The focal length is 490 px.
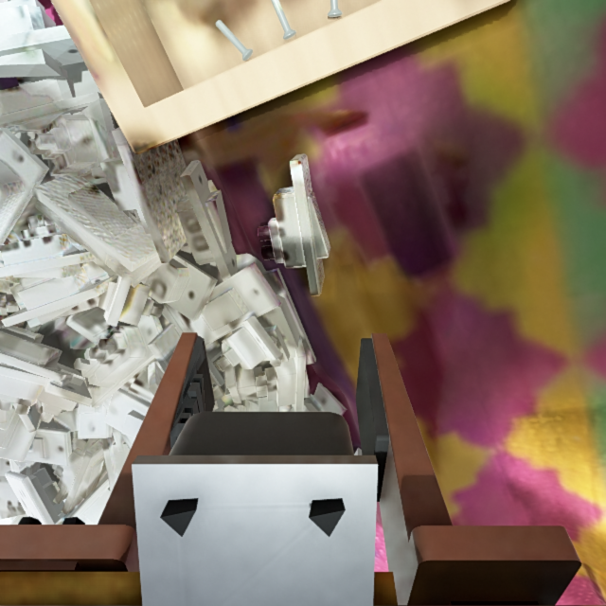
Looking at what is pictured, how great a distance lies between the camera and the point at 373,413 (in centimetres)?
11.5

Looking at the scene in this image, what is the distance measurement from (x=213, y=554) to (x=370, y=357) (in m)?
0.082

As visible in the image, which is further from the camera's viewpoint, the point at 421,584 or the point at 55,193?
the point at 55,193

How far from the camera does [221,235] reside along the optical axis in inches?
8.82

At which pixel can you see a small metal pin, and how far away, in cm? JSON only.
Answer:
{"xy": [245, 55], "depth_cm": 17.8}

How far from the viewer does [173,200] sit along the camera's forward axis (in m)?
0.213

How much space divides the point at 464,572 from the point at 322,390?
196 mm

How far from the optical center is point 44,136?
19.0cm

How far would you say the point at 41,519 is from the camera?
11.82 inches

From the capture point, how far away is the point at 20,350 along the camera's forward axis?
0.818 ft

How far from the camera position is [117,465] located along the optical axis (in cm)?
30.6

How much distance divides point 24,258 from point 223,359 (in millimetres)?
101

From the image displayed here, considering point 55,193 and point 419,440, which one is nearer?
point 419,440

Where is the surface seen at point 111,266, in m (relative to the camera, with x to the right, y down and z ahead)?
(-0.083, -0.016, 0.211)

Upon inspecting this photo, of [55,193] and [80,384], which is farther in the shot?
[80,384]

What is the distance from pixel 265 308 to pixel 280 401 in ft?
0.201

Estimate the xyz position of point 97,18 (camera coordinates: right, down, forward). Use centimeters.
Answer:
(-6.5, -8.9, 15.4)

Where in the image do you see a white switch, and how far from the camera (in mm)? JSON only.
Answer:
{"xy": [297, 244], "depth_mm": 200}

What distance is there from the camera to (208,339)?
0.248 m
